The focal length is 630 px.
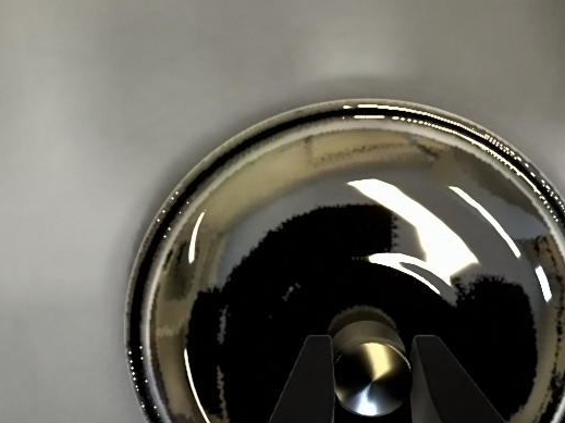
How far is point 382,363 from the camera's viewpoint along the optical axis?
0.106 meters

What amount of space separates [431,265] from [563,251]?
0.086ft

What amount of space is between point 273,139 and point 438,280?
0.130 feet

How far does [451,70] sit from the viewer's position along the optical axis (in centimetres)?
11.8

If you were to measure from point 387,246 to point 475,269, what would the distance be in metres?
0.017

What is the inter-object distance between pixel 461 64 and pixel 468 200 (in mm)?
26

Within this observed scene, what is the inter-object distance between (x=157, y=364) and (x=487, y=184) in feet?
0.233

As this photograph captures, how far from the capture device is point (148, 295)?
12.2 centimetres

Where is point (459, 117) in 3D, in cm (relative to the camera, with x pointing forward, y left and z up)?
(11.6, -3.3, 1.7)

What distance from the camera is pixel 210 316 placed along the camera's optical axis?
0.382 feet

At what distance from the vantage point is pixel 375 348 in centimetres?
10.6

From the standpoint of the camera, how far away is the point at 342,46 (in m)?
0.118

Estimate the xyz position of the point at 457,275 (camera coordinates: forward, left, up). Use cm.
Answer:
(11.3, -3.2, -1.2)

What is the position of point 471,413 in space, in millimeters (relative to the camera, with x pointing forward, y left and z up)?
(88, -27, -29)

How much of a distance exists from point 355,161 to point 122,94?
46mm

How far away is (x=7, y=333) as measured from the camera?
130 millimetres

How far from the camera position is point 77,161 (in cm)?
12.3

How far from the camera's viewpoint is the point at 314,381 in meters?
0.095
